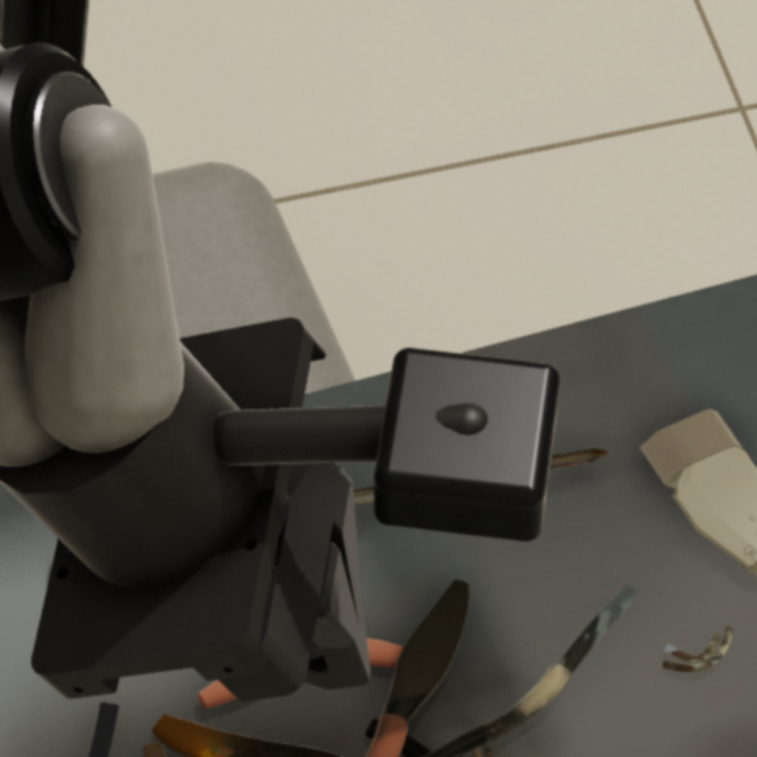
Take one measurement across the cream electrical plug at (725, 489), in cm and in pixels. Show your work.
Real size ≈ 3.0 cm
Edges: (687, 516), (756, 468)
Size in pixels = √((756 - 687)² + (516 - 468)²) = 84 px
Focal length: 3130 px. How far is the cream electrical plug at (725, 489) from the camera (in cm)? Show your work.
Distance from the camera = focal length × real size / size in pixels = 3130 × 3.0 / 84 = 111.8 cm
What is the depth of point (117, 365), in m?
0.751
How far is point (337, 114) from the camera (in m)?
2.051
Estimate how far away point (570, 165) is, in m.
2.063
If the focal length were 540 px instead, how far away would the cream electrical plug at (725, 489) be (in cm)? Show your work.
Distance from the camera = focal length × real size / size in pixels = 540 × 3.0 / 84 = 19.3 cm
